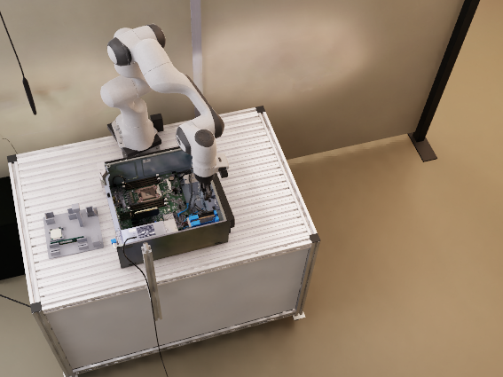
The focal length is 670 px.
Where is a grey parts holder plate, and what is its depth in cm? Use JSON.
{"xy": [73, 222], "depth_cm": 282.0}
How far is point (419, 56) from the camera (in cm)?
365.1
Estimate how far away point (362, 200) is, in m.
4.005
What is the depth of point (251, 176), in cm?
301.9
